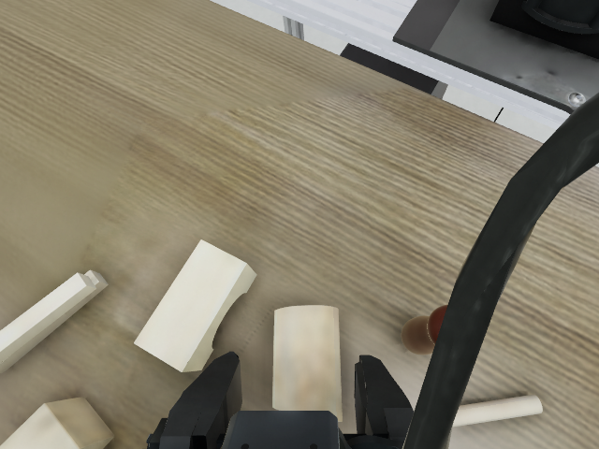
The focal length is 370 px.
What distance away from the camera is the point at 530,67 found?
0.846ft

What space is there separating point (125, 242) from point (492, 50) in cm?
28.8

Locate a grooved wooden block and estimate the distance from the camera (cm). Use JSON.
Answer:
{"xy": [293, 364], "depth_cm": 17.4}

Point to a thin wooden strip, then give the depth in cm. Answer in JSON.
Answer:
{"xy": [81, 288], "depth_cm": 20.6}

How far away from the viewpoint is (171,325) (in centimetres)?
18.6

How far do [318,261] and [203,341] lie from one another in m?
0.078

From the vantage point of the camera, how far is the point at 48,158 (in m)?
0.260

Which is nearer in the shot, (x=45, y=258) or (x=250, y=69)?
(x=45, y=258)

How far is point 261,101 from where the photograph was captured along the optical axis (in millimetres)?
264

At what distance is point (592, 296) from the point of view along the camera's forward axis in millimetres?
201

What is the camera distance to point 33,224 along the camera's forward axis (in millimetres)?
244

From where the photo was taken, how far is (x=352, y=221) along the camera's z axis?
22.8 cm

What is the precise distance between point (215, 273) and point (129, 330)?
0.068 metres

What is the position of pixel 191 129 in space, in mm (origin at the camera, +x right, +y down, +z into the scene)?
(-74, -66, 260)

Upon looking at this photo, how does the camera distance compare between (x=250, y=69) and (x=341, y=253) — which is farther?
(x=250, y=69)

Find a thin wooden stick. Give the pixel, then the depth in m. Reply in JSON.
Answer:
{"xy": [518, 402], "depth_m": 0.179}

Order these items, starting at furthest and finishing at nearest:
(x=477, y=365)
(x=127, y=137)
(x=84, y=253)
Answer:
(x=127, y=137), (x=84, y=253), (x=477, y=365)

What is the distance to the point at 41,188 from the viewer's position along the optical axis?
0.252m

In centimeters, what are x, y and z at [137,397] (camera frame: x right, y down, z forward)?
(-8.7, 9.3, 20.3)

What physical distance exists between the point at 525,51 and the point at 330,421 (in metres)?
0.292
